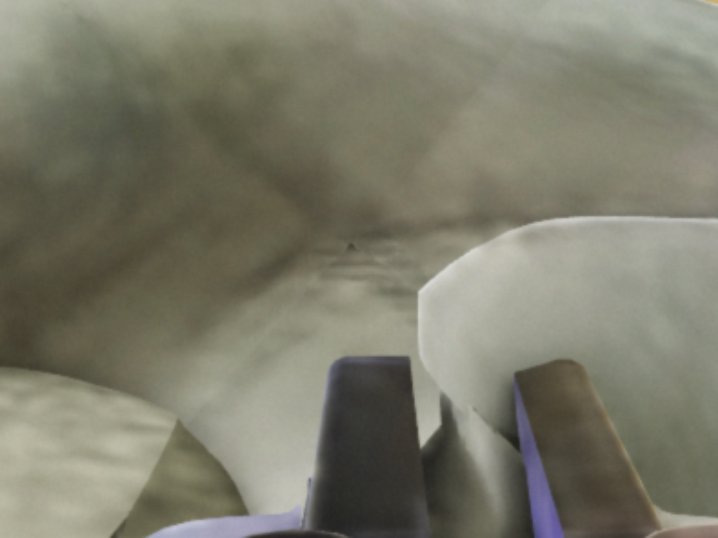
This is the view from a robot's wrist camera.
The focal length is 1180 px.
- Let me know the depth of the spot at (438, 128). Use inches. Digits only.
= 6.1
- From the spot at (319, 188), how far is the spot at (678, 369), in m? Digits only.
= 0.062
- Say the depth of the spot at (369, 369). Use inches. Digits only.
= 3.8
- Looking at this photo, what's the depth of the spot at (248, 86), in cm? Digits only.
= 14.7
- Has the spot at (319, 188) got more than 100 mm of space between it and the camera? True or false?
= true
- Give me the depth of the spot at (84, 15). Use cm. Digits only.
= 13.5
